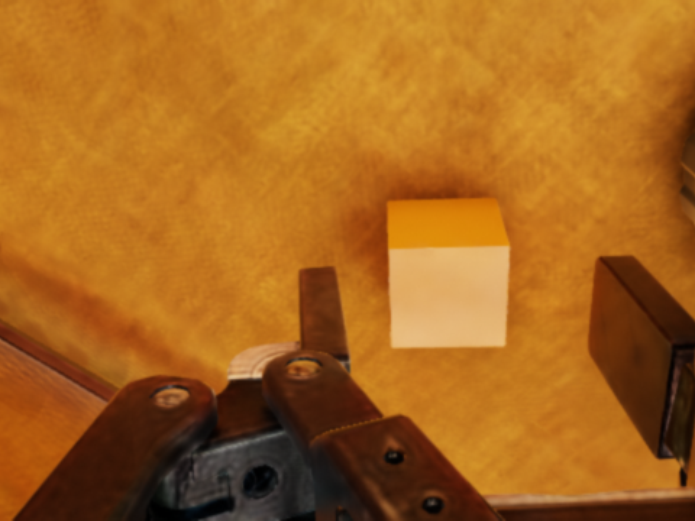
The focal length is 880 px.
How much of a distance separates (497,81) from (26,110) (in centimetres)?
10.8

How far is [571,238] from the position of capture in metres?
0.211

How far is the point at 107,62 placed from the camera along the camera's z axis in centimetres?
19.5

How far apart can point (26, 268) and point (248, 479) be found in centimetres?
12.6

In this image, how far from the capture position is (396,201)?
206 mm

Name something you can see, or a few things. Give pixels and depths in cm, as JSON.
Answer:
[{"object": "orange cube", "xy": [442, 298], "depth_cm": 19.0}]

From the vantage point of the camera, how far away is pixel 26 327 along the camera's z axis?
24.5cm

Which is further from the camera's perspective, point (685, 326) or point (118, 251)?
point (118, 251)

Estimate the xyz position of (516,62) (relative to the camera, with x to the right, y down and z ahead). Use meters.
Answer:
(0.037, -0.043, 0.193)

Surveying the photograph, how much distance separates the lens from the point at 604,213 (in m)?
0.209

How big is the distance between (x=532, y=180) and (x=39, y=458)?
125 millimetres

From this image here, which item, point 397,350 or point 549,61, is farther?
point 397,350

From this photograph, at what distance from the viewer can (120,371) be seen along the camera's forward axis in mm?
247

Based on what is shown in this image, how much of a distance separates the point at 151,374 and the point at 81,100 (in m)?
0.081

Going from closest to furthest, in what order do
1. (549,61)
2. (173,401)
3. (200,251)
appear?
(173,401) → (549,61) → (200,251)

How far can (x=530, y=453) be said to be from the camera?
9.57 inches

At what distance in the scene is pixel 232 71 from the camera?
195mm

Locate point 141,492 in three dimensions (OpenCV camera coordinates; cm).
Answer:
(-2.4, 2.7, 10.1)
